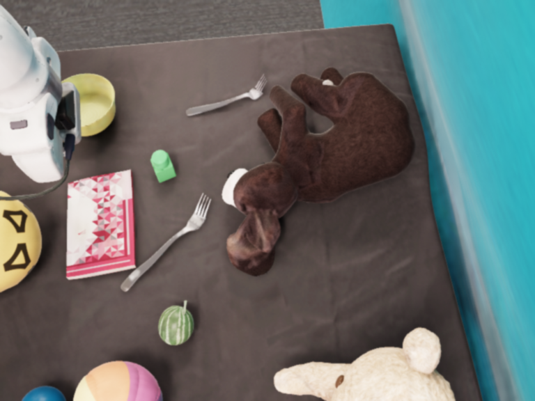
- Find the true width of the green striped sphere at (173,326).
[1] 2 cm [2] 1 cm [3] 5 cm [4] 10 cm
- [3]
- what depth is the dark brown plush toy at (334,159) at
[1] 36 cm [2] 84 cm [3] 55 cm [4] 24 cm
- [2]
- Compute the depth of the silver fork at (196,221) in camera coordinates.
[1] 92 cm [2] 46 cm [3] 65 cm
- [1]
